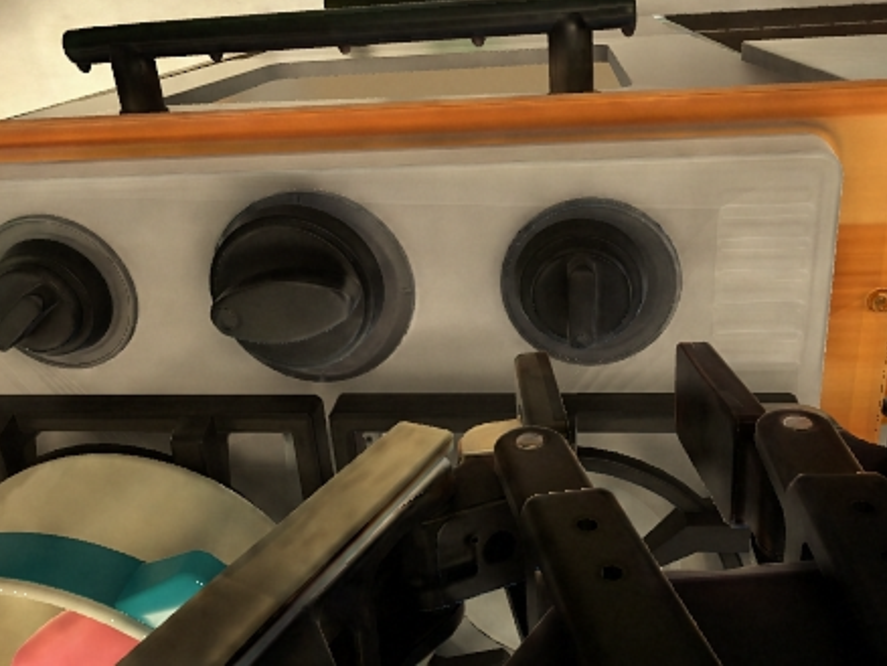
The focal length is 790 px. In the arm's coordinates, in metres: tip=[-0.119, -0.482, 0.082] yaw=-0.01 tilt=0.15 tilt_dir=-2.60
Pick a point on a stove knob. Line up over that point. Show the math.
Stove knob: at (582, 280)
Going straight down, the gripper lands at: (601, 304)
Error right in the image ~ -0.005 m
Error up in the image ~ 0.010 m
Image right, in the arm's axes = (cos(yaw), sin(yaw)) = (cos(-0.01), sin(-0.01)) = (1.000, -0.010)
Image up, in the arm's axes = (-sin(yaw), cos(yaw)) = (0.010, 1.000)
Move = error right * image right + error up * image up = -0.005 * (1.000, -0.010) + 0.010 * (0.010, 1.000) = (-0.005, 0.010) m
Target = tip + move = (-0.119, -0.482) + (-0.005, 0.010) = (-0.124, -0.472) m
Distance to move = sqrt((-0.005)**2 + 0.010**2) = 0.011 m
Lined up before moving (within 0.02 m)? 0.011 < 0.02, so yes
